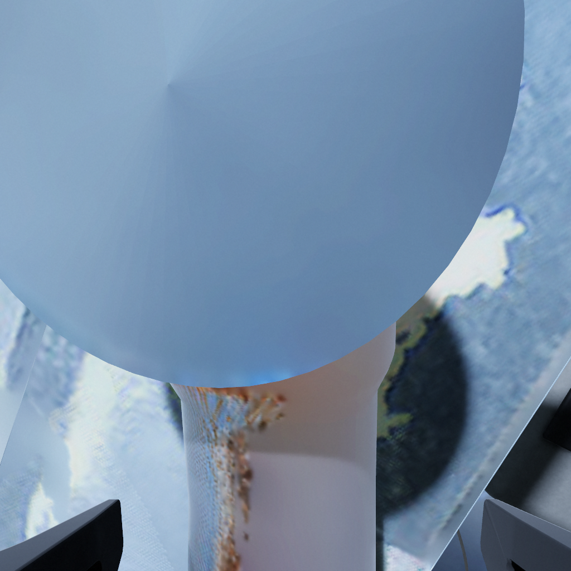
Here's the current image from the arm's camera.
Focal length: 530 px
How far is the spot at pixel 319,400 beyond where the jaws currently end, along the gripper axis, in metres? 0.007 m
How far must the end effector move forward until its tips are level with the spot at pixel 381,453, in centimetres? 6.8 cm
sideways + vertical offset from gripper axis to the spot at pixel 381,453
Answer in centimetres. right by 3.3 cm, down by 2.1 cm
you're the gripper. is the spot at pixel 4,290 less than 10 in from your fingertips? yes
